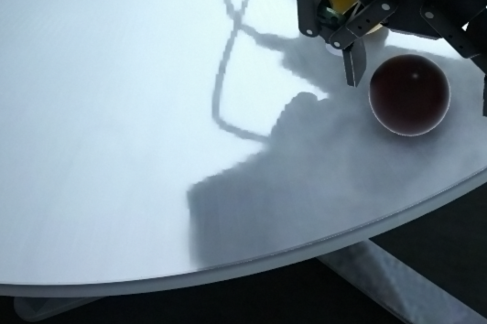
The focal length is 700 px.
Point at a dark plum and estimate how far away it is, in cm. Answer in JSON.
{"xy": [419, 94], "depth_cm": 43.6}
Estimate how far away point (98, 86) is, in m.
0.536
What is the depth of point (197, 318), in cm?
118.6
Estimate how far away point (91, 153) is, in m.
0.491
